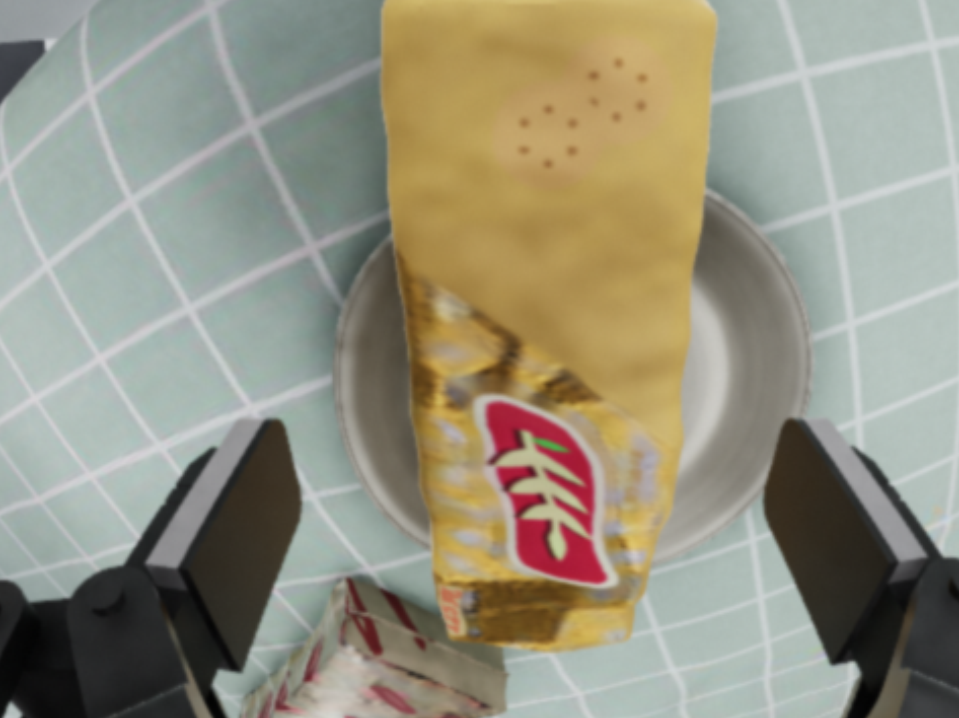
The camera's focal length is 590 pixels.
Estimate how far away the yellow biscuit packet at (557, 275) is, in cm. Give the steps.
True size ≈ 5.3 cm
Opposite edges: (397, 275), (690, 275)
Size in the image = 690 - 397 = 293 px
Distance = focal length × true size / size in the image = 590 × 5.3 / 293 = 10.7 cm
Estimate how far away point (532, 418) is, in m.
0.119
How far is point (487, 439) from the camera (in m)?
0.121
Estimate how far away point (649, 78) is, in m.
0.085
